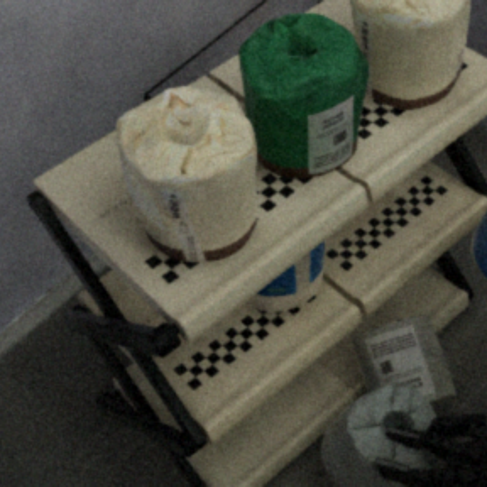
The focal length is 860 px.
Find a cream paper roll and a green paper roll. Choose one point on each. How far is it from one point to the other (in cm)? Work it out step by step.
Cream paper roll: pixel (205, 171), depth ~ 71.6 cm
Green paper roll: pixel (306, 105), depth ~ 77.7 cm
Gap across the image ~ 11.0 cm
Depth gap = 77.7 - 71.6 = 6.1 cm
Straight-line distance = sqrt(gap across the image**2 + depth gap**2) = sqrt(11.0**2 + 6.1**2) = 12.6 cm
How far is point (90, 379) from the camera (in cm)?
123.1
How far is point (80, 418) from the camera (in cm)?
119.4
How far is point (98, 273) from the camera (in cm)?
135.1
